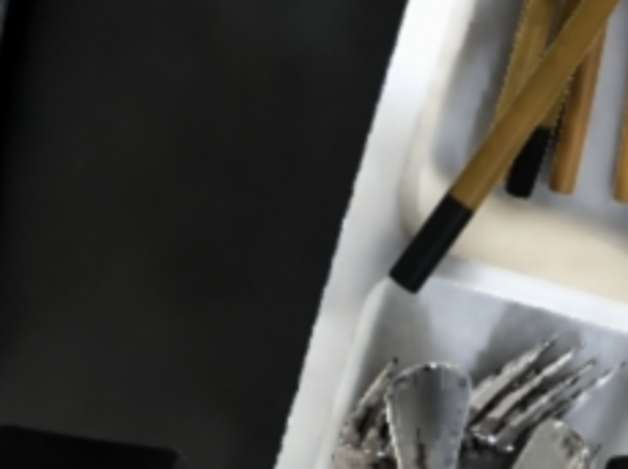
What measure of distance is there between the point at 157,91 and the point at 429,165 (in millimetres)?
73

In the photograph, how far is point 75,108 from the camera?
0.597 feet

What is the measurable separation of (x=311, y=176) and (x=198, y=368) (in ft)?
0.23

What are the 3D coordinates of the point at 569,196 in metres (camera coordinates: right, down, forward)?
(0.063, -0.009, 0.162)

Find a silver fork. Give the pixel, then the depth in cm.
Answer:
[434,404], 15.5 cm

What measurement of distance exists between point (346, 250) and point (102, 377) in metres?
0.11

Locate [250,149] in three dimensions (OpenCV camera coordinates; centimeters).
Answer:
(-1.6, -2.2, 17.7)

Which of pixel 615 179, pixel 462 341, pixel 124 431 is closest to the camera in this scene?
pixel 615 179

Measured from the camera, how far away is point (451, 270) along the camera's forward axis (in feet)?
0.43

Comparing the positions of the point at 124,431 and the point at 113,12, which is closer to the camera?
the point at 113,12

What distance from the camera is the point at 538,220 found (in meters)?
0.16

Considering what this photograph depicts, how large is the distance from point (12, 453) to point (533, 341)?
5.94 inches

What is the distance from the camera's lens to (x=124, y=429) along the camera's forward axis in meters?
0.22

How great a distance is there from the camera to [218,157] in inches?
7.04

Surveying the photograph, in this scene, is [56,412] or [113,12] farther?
[56,412]

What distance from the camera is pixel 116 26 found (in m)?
0.17

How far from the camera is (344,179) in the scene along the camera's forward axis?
0.573ft

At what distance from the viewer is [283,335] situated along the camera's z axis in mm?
193
